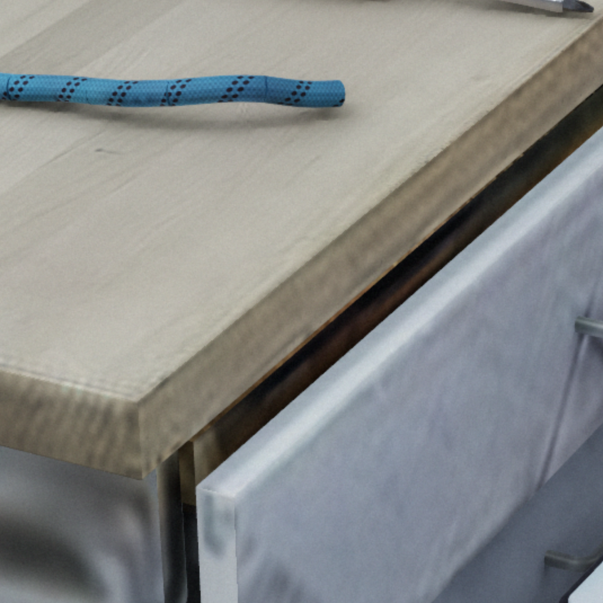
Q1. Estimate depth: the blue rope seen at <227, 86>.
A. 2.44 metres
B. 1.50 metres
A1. B.

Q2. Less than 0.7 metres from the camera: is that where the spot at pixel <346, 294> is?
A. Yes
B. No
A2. B.

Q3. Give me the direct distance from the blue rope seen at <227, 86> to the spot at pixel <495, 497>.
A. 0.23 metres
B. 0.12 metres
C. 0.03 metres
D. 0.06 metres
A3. A.

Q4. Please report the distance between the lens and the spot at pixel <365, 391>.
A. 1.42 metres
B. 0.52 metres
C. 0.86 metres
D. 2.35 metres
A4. A.

